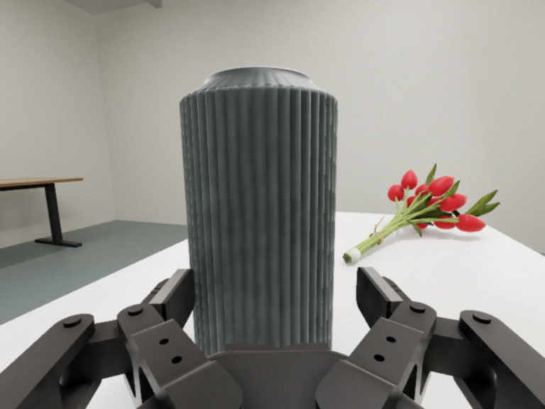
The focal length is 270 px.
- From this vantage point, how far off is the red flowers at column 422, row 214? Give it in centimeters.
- Roughly 52.8 cm
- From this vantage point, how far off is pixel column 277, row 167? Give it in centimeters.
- Roughly 13.2 cm
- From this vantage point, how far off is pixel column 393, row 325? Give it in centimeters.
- Roughly 8.0 cm
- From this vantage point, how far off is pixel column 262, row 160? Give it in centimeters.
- Roughly 13.0 cm
